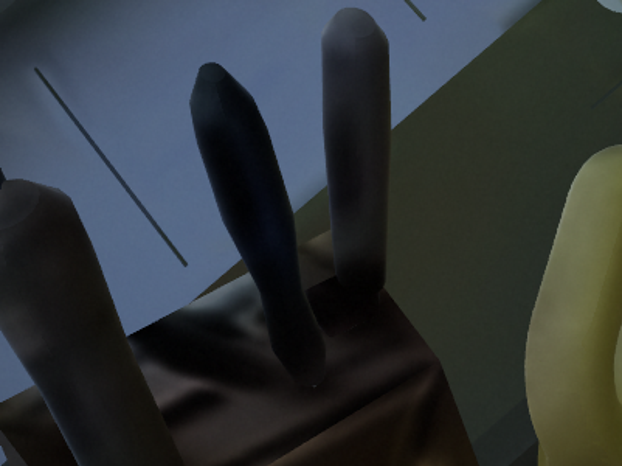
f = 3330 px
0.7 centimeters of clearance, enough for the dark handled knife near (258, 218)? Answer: No
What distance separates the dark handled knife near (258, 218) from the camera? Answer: About 83.2 centimeters
